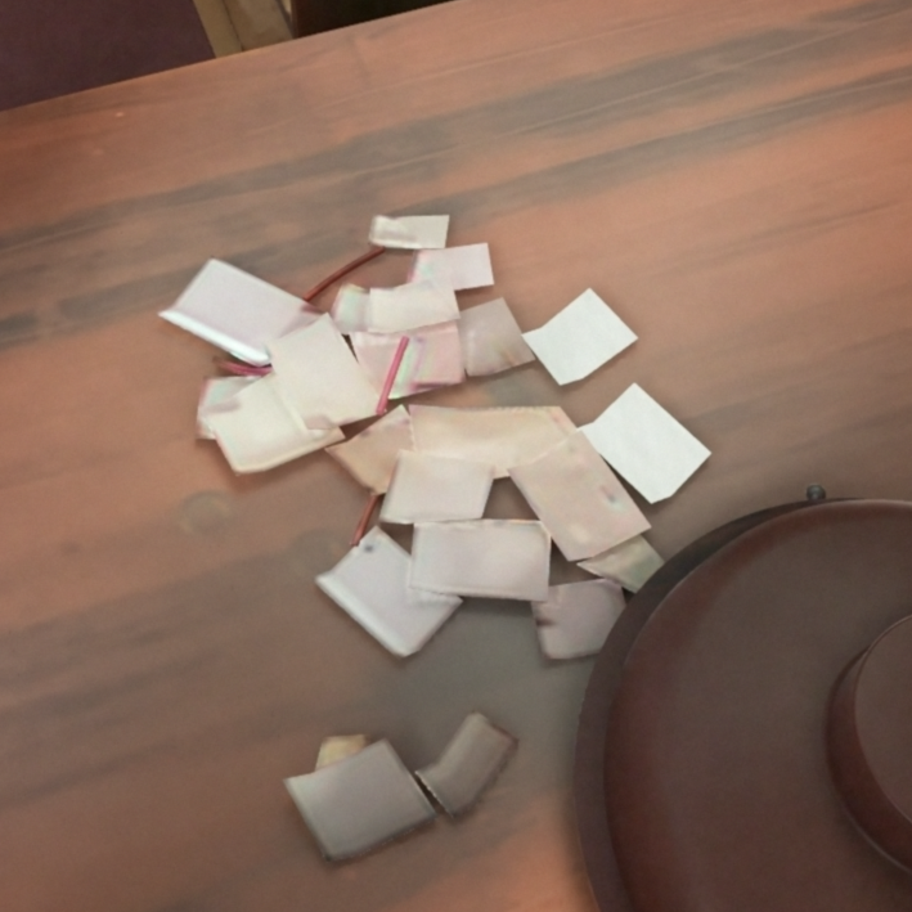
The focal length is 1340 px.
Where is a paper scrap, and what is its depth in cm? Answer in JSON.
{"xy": [417, 476], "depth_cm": 33.7}
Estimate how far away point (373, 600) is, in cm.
32.1
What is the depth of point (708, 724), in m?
0.268
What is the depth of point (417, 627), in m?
0.317
